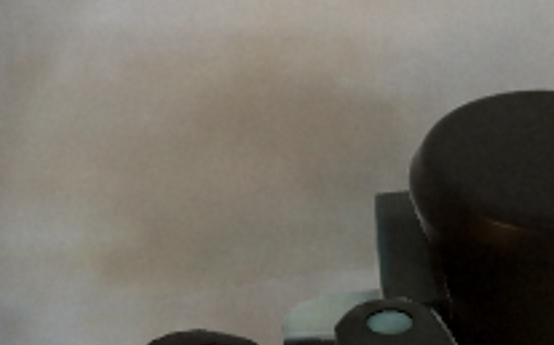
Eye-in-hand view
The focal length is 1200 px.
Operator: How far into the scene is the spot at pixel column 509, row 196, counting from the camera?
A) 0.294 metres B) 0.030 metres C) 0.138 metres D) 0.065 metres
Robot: C)
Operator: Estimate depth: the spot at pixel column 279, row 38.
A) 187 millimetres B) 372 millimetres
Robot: A)
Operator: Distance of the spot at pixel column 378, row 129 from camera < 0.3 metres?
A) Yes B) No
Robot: A)
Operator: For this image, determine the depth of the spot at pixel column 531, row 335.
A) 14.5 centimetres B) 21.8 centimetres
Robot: A)
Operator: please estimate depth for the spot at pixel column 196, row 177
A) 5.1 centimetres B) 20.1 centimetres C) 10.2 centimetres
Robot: B)
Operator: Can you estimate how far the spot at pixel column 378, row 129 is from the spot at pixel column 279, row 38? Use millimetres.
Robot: 24 millimetres
